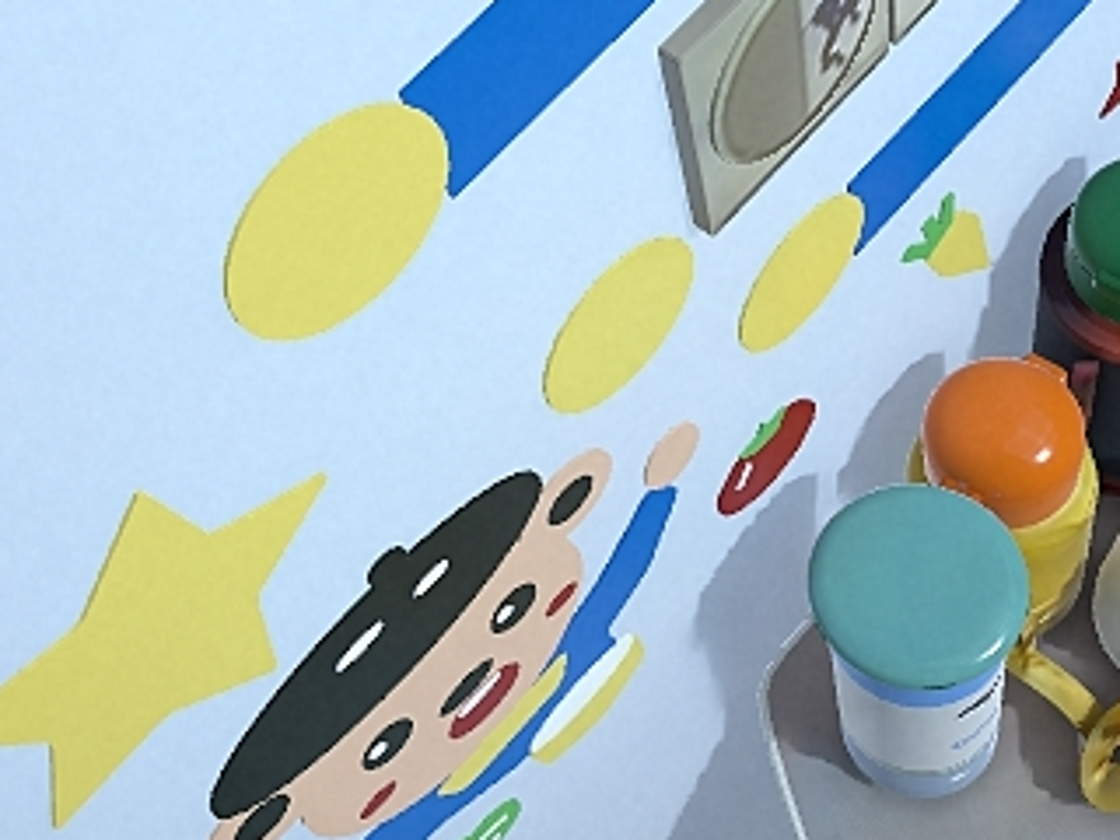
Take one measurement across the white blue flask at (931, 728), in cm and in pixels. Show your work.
Physical size ≈ 6.6 cm
Edges: (840, 724), (997, 731)
Size in the image = sqrt((997 - 840)^2 + (731 - 724)^2) = 157 px
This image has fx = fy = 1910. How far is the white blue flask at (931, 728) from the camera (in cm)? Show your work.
Depth = focal length * physical size / size in the image = 1910 * 6.6 / 157 = 80.3 cm
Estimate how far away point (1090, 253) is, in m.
0.77
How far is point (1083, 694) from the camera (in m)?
0.85
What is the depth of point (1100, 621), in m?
0.86
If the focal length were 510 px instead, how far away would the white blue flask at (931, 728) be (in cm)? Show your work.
Depth = focal length * physical size / size in the image = 510 * 6.6 / 157 = 21.4 cm
